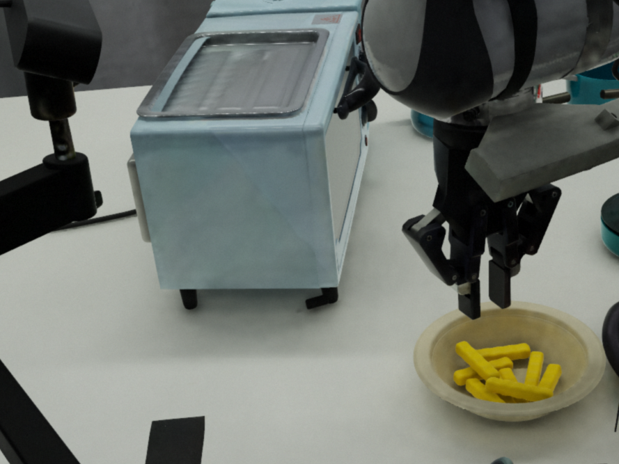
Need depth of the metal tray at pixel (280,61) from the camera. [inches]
44.2
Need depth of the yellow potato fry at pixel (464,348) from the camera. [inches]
37.0
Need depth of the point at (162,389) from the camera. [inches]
38.6
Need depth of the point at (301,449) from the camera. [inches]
35.0
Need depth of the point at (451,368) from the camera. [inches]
37.4
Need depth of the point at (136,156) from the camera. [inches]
39.2
